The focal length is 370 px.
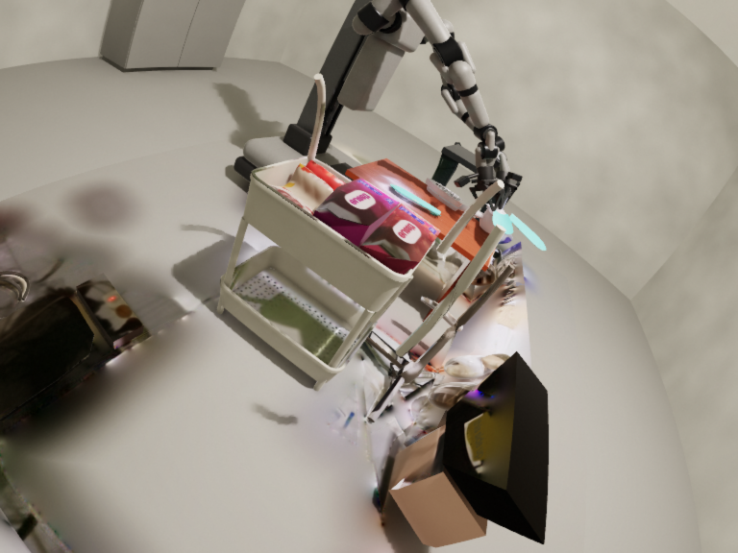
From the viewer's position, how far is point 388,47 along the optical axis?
1.063 meters

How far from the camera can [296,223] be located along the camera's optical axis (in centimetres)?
66.7

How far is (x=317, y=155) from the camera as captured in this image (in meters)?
1.434

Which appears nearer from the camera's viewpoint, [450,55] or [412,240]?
[412,240]

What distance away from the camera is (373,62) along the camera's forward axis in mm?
1094

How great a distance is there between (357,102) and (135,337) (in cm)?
101.8

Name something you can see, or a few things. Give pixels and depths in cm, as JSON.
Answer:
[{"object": "red tissue pack", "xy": [403, 234], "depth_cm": 69.3}, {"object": "white trolley cart", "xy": [300, 314], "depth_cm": 98.1}]

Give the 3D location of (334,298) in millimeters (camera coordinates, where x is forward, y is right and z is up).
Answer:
(1024, -96, -61)

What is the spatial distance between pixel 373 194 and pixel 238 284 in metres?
0.444

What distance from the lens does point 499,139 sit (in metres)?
1.254

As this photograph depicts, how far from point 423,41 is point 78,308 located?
1415 mm

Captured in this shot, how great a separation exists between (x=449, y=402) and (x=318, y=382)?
0.323m

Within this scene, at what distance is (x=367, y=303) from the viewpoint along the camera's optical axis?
0.686m

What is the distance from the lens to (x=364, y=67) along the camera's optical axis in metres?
1.113

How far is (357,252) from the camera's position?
0.636 meters

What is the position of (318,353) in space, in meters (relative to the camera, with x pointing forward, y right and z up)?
(0.909, -0.128, -0.197)

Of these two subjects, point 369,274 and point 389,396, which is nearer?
point 369,274

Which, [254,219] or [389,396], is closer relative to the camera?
[254,219]
